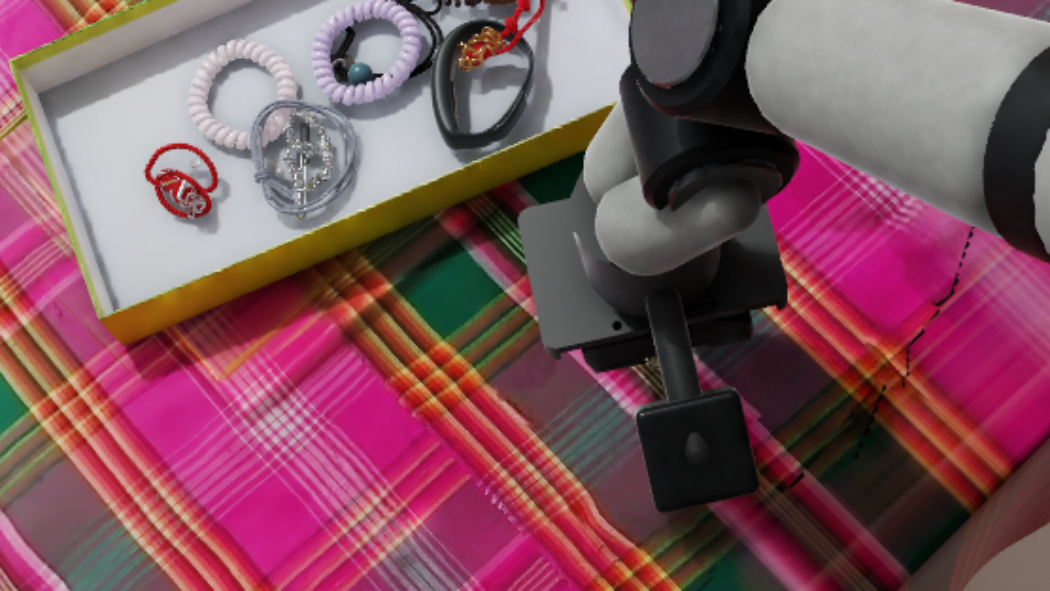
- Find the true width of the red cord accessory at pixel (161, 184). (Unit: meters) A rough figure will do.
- 0.03 m
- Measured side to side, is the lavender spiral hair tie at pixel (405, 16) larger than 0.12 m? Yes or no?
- no
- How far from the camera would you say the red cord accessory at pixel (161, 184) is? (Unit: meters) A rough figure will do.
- 0.94 m from the camera.
